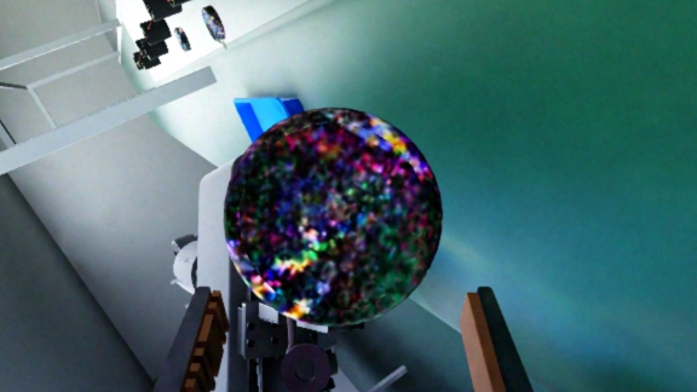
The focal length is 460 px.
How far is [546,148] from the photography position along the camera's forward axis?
372mm

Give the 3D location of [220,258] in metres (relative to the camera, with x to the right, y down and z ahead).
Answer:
(-0.068, 0.033, 0.247)

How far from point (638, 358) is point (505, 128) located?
0.747 ft

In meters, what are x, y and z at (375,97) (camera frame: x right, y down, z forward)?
(0.034, -0.122, 0.577)

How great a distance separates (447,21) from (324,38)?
255 mm

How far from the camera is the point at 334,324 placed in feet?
0.514

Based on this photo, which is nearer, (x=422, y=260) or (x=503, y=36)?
(x=422, y=260)

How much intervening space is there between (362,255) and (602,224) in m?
0.281

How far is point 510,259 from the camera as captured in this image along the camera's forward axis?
1.620ft

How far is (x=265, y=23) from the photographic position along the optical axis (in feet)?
2.527

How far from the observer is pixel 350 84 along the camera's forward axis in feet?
2.036

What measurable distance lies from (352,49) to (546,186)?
294 millimetres

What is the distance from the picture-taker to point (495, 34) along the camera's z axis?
1.184ft

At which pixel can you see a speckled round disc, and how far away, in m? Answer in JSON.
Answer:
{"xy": [301, 196], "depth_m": 0.155}

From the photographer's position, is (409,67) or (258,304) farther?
(409,67)

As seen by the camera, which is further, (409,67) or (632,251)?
(409,67)

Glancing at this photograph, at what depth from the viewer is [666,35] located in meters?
0.256

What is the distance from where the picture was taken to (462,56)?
0.405m
